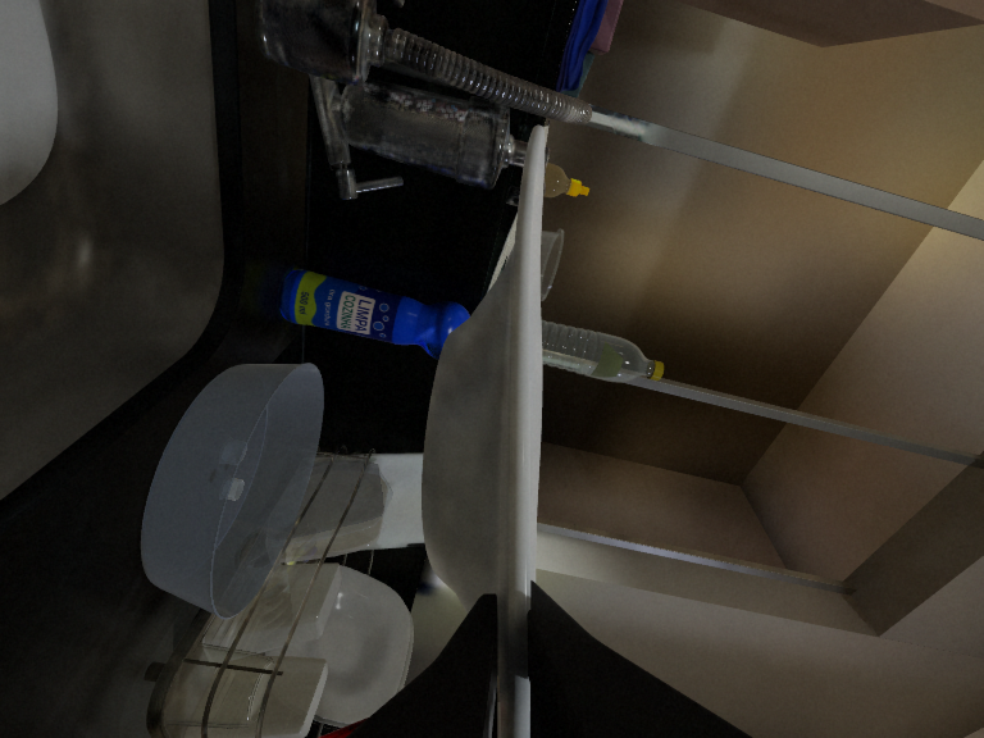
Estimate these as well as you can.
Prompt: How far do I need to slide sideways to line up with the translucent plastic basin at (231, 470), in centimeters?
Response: left 21.8 centimetres

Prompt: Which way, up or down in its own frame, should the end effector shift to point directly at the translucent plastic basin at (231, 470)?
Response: down

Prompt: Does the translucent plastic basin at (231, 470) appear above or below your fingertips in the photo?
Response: above

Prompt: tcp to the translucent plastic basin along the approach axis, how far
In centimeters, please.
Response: 27.7 centimetres

